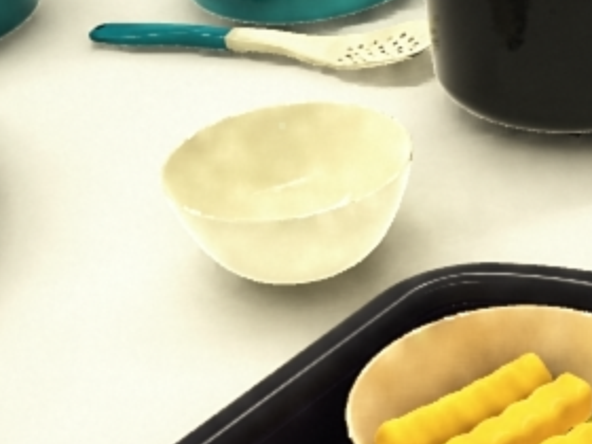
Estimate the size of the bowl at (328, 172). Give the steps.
True size ≈ 7.9 cm
Opposite edges: (163, 192), (403, 192)
Size in pixels = 403 − 163 = 240 px
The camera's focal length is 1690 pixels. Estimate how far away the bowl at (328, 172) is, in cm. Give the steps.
Distance from the camera = focal length × true size / size in pixels = 1690 × 7.9 / 240 = 55.6 cm
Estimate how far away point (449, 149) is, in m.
0.62
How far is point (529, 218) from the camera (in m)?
0.58
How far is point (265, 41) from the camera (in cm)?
70.2
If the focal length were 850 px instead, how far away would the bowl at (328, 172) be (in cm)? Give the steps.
Distance from the camera = focal length × true size / size in pixels = 850 × 7.9 / 240 = 28.0 cm
